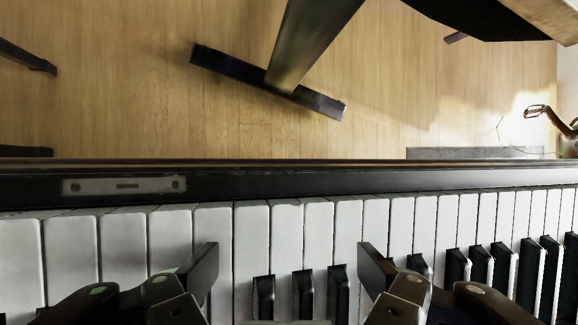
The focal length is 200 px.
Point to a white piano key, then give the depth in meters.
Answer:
(469, 220), 0.178 meters

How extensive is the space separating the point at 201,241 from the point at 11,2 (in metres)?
1.189

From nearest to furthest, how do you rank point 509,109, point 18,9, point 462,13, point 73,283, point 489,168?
point 73,283
point 489,168
point 462,13
point 18,9
point 509,109

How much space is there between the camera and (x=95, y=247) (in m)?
0.109

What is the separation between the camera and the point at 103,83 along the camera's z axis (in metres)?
0.735

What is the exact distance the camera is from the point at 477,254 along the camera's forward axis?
6.92 inches

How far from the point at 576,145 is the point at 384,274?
1748mm

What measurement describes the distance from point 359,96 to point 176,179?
102.6 centimetres

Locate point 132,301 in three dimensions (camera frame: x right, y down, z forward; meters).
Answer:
(-0.058, 0.051, 0.073)

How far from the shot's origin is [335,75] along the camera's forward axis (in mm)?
967

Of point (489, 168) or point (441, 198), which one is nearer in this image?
point (441, 198)

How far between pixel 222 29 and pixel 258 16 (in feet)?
0.553

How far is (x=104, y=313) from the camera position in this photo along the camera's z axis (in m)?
0.068

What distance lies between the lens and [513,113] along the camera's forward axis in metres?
1.280

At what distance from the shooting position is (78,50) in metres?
0.716

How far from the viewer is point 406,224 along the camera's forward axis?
0.161 m

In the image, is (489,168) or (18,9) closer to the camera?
(489,168)

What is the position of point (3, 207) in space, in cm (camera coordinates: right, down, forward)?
(-16.4, 2.6, 11.4)
